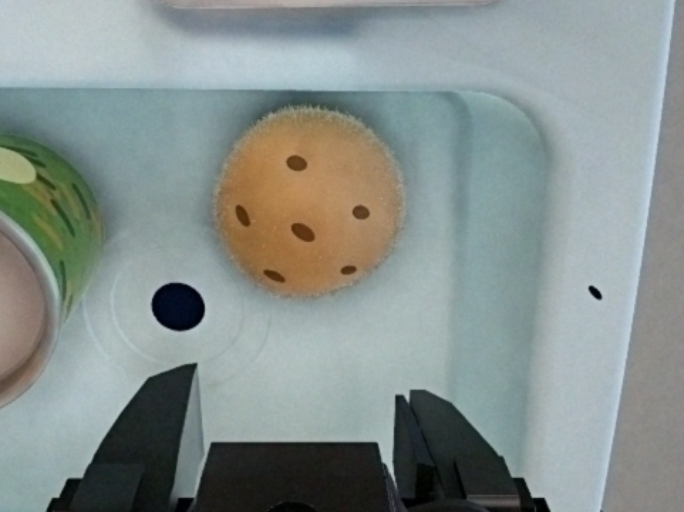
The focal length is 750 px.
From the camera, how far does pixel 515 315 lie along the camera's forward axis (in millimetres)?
212

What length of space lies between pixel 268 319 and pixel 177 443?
0.336 feet

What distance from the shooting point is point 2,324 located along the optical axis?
0.627 ft

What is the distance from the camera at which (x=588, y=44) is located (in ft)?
0.565

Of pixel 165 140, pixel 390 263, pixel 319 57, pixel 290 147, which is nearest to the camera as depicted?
pixel 319 57

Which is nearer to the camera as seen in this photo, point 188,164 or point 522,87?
point 522,87

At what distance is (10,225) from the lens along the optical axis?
0.571 ft

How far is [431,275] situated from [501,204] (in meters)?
0.047

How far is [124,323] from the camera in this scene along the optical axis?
255mm

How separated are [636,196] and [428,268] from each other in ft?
0.266

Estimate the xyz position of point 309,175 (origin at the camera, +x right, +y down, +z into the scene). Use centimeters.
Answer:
(-0.9, -2.2, 20.8)

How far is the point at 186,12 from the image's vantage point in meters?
0.163

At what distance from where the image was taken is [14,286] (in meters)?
0.188

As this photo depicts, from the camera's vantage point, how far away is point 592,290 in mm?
195

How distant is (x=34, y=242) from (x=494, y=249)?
0.127 meters

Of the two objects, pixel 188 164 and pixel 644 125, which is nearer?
pixel 644 125

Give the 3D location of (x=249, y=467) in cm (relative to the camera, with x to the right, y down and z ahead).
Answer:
(-1.3, 2.9, 10.5)
